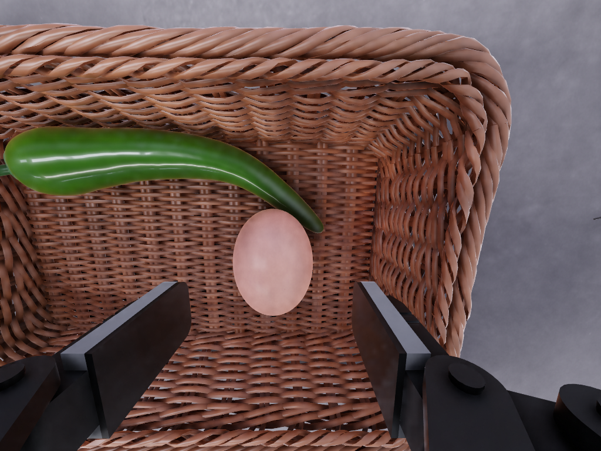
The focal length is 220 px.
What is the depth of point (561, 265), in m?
0.160
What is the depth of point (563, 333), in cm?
17.1
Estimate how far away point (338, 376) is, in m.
0.136
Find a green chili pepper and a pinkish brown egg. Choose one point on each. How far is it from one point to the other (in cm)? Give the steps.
Green chili pepper: at (51, 152), depth ≈ 9.8 cm
Pinkish brown egg: at (289, 259), depth ≈ 10.1 cm
Gap in the image plane ≈ 11.8 cm
Depth gap = 10.1 - 9.8 = 0.3 cm
Straight-line distance = sqrt(gap in the image plane^2 + depth gap^2) = sqrt(11.8^2 + 0.3^2) = 11.8 cm
